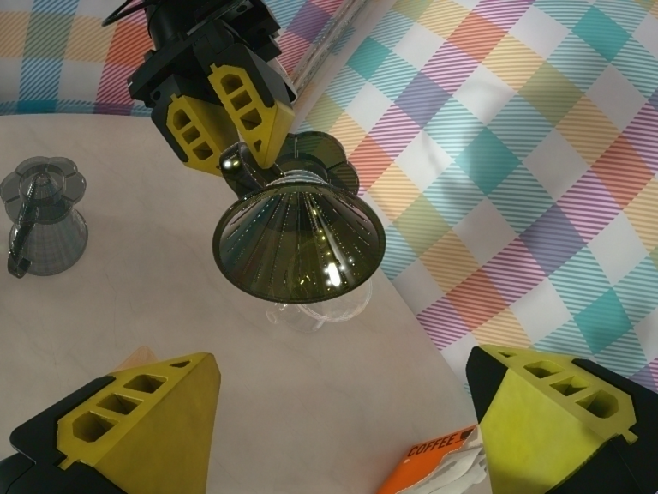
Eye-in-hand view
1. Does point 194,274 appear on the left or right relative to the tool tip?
Left.
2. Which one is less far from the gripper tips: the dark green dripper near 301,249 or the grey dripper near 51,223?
The dark green dripper.
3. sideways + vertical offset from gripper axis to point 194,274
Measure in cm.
Left by 16.8 cm, down by 9.1 cm.
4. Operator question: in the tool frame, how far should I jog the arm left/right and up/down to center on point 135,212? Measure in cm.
Left by 25.8 cm, down by 1.8 cm.
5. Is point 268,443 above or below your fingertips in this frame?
Below.
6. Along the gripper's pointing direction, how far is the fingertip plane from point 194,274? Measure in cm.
21.7 cm.
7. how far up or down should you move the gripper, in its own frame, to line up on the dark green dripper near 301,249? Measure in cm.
Down by 1.9 cm.
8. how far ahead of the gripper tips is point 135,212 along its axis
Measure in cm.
24.7 cm.
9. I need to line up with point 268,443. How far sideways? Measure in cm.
Left by 6.7 cm.
